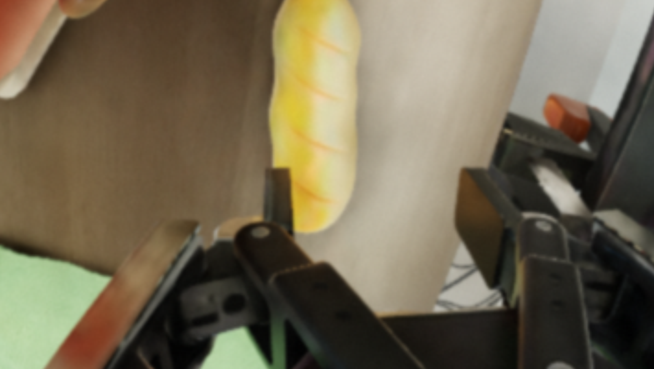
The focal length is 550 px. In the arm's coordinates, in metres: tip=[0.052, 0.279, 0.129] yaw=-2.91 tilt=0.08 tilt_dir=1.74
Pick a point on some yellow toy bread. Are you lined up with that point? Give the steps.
Yellow toy bread: pixel (319, 54)
Going straight down, the gripper lands at: (356, 134)
Gap right in the picture ≈ -0.015 m
Gap up in the picture ≈ 0.035 m
Picture right, in the arm's axes = (cos(yaw), sin(yaw)) = (cos(-2.91), sin(-2.91)) = (-0.973, -0.230)
Picture up, in the arm's axes = (-sin(yaw), cos(yaw)) = (0.230, -0.973)
Move = gap right × picture right + gap up × picture up = -0.015 × (-0.973, -0.230) + 0.035 × (0.230, -0.973) = (0.023, -0.031) m
Goal = tip + move = (0.052, 0.279) + (0.023, -0.031) = (0.075, 0.248) m
Length of the move = √(0.023² + (-0.031)²) = 0.039 m
Lined up (within 0.02 m)? 0.039 ≥ 0.02, so no
